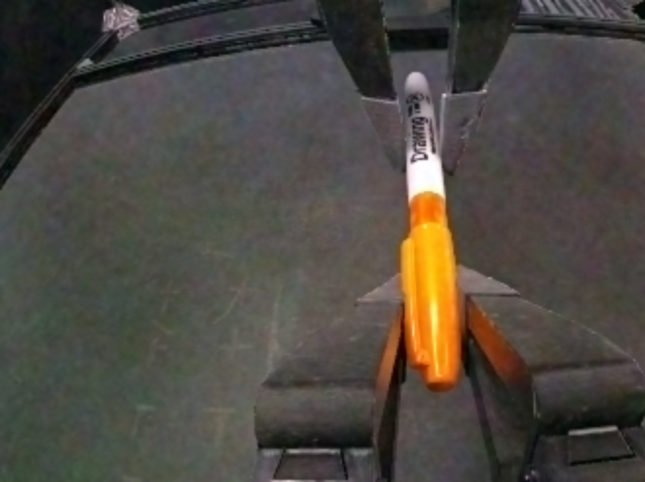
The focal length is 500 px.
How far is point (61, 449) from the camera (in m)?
0.231
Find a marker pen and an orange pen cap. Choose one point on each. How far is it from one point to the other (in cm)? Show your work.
Marker pen: pixel (419, 139), depth ≈ 16.9 cm
Orange pen cap: pixel (429, 340), depth ≈ 12.1 cm
Offset across the image ≈ 6.6 cm
Depth offset = 16.9 - 12.1 = 4.8 cm
Total distance = √(offset across the image² + depth offset²) = √(6.6² + 4.8²) = 8.2 cm
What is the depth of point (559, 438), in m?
0.076
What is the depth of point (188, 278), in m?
0.301
